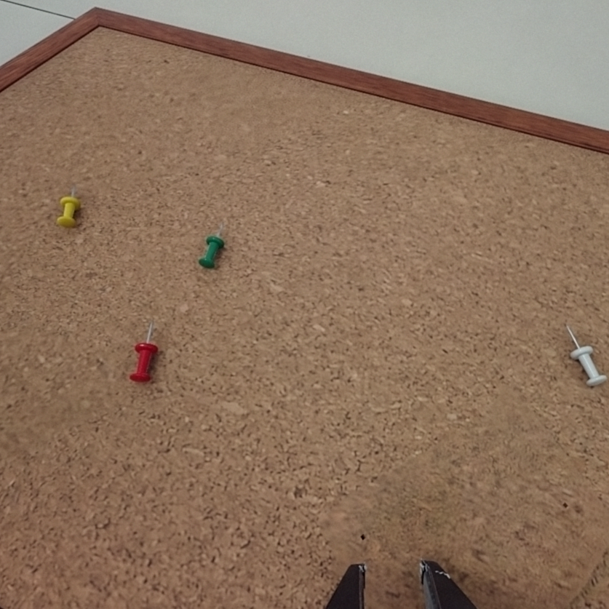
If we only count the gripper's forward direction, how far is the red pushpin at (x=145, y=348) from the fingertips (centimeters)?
The red pushpin at (x=145, y=348) is 6.2 cm ahead.
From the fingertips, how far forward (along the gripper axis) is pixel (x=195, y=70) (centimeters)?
Pixel (x=195, y=70) is 21.5 cm ahead.
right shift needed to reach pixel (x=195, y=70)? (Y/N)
N
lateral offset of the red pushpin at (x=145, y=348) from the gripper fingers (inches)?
3.3 in left, approximately.
